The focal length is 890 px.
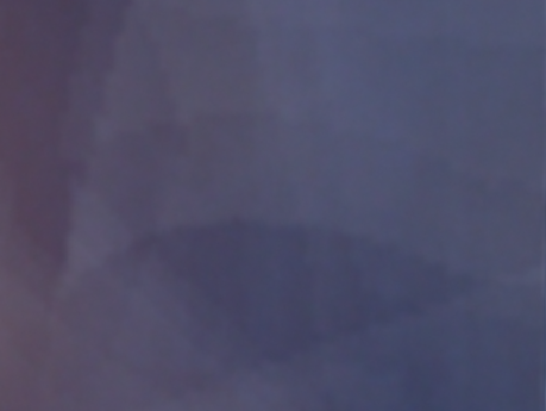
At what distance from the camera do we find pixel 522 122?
8.1cm

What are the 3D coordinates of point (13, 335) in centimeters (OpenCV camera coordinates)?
(-5.0, 2.5, 17.3)

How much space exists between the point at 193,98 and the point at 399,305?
0.145 ft

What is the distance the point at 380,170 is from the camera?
3.74 inches

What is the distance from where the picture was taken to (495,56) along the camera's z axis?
0.273 feet

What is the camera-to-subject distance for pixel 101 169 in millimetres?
142

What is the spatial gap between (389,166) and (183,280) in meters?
0.043

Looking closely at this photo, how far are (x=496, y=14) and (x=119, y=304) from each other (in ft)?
0.264

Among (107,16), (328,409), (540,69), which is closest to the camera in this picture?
(540,69)

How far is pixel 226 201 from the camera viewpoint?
0.117 m

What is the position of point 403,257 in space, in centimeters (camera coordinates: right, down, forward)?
(1.4, 0.6, 9.3)

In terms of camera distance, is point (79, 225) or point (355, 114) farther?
point (79, 225)

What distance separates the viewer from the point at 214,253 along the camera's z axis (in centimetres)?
11.9

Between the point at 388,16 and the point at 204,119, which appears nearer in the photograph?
the point at 388,16

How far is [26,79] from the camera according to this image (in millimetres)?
162

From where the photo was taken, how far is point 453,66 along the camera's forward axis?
87mm

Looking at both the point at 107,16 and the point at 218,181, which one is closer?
the point at 218,181

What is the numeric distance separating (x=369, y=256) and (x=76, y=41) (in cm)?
7.3

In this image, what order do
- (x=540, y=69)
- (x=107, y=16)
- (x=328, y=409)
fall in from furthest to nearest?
(x=107, y=16), (x=328, y=409), (x=540, y=69)

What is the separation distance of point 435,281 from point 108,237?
0.219 ft

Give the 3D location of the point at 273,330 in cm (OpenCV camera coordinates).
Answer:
(0.0, 1.5, 11.1)

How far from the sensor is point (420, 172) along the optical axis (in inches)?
3.58

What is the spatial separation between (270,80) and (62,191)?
0.194ft
